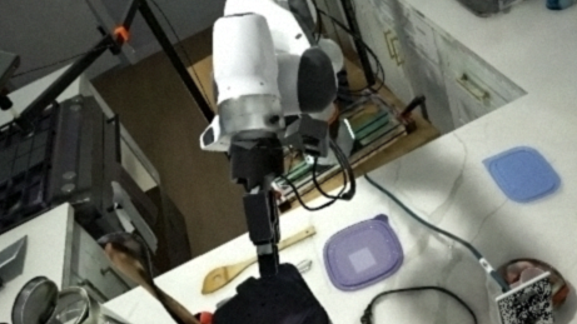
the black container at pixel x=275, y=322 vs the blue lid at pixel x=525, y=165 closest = black container
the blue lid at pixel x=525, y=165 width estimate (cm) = 12.4
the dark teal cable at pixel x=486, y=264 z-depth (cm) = 79.4
